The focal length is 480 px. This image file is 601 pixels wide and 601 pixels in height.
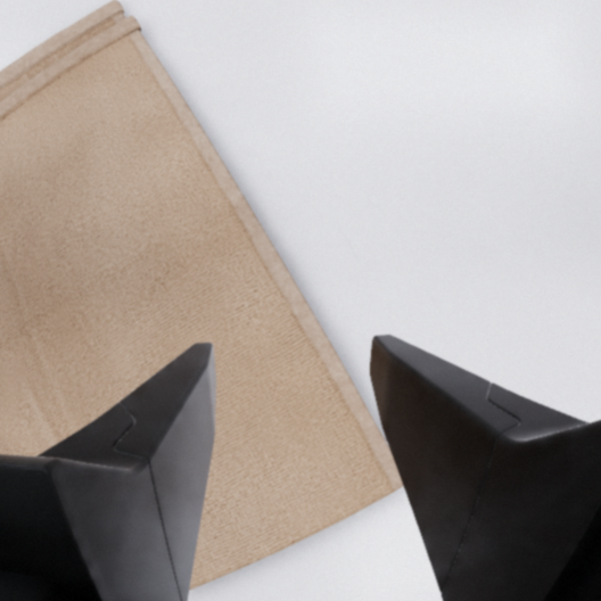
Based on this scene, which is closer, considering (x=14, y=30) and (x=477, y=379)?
(x=477, y=379)

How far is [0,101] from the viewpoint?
1.002 feet

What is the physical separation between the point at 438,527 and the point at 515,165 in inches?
11.22

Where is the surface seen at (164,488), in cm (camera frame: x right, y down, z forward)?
(-1.8, 2.6, 6.1)

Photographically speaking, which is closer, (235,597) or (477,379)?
(477,379)

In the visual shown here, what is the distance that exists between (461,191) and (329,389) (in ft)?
0.495

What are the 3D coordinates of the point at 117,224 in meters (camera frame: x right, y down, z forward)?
(-0.113, -0.048, 0.284)

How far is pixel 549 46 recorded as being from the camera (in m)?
0.314

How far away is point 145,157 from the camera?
0.291 meters

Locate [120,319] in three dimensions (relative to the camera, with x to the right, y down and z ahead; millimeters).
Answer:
(-108, 11, 276)

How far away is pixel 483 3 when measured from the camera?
319 mm

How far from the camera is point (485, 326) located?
0.283 m

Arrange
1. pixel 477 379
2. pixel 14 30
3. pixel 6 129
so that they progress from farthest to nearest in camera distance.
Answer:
pixel 14 30, pixel 6 129, pixel 477 379

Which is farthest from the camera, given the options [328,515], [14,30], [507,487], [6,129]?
[14,30]

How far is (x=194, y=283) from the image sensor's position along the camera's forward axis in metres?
0.278

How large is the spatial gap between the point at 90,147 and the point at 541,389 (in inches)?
13.15

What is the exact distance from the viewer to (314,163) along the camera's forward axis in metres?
0.298

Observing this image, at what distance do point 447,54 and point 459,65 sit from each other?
1.2 centimetres

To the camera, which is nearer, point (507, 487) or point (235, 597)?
point (507, 487)

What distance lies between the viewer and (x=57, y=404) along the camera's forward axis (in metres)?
0.268

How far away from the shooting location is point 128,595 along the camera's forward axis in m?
0.045

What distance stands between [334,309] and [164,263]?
4.12 inches

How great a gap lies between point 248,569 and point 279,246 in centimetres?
20.0
